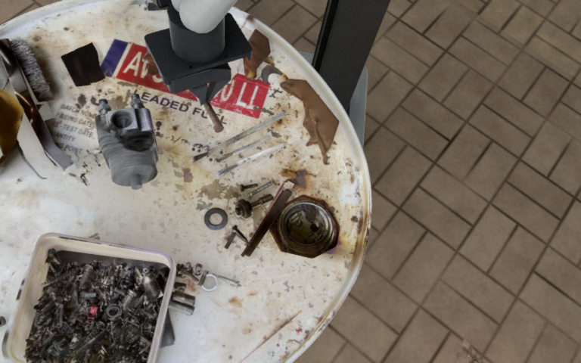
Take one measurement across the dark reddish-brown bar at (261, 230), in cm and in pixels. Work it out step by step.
Real size ≈ 10.1 cm
Edges: (246, 255), (288, 189)
Size in the image = √((288 - 246)² + (255 - 189)²) = 78 px
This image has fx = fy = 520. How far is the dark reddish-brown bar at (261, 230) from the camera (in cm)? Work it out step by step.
Distance = focal length × real size / size in the image = 520 × 10.1 / 78 = 67.3 cm
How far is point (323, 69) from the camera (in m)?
1.251
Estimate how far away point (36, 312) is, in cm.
55.8
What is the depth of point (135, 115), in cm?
59.2
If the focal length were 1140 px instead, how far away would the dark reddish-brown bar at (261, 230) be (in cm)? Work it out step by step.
Distance = focal length × real size / size in the image = 1140 × 10.1 / 78 = 147.6 cm
